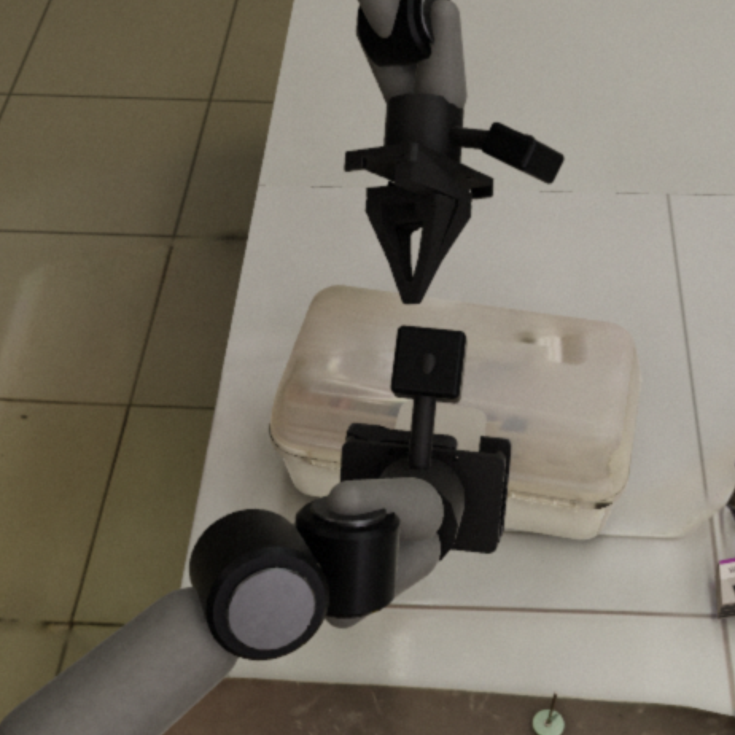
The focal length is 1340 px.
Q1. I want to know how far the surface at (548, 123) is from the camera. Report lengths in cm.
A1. approx. 144 cm

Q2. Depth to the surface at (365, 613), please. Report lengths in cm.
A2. approx. 73 cm

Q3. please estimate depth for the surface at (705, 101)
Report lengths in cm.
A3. approx. 145 cm

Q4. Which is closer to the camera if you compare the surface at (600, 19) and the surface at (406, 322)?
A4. the surface at (406, 322)

